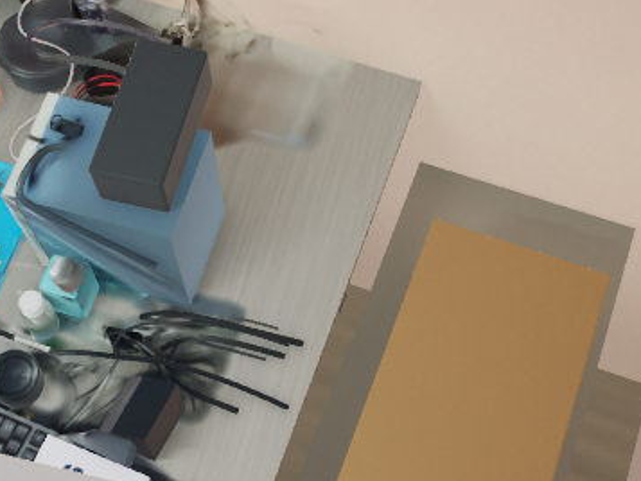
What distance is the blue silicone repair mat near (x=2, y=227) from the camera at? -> About 1.33 m.
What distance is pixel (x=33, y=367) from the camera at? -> About 1.21 m.
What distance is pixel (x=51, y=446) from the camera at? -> About 1.12 m.
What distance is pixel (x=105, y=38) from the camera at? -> About 1.44 m.
